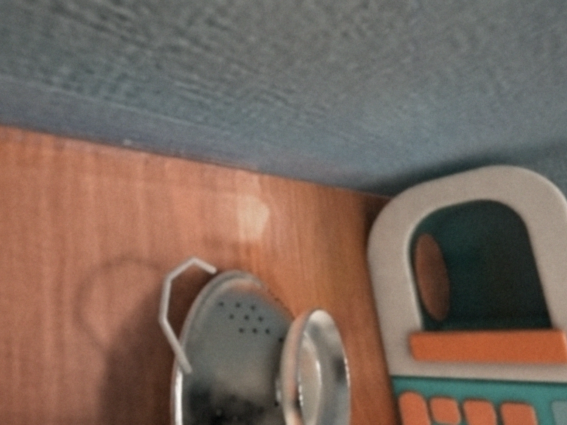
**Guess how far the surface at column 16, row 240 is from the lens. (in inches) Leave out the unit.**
5.1

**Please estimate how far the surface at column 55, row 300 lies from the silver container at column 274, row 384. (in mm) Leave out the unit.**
87

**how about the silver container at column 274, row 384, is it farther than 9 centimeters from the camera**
Yes

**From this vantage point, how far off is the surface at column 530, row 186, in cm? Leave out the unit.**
26.6

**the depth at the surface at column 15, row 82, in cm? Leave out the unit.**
11.4

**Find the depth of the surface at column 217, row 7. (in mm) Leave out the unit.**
96

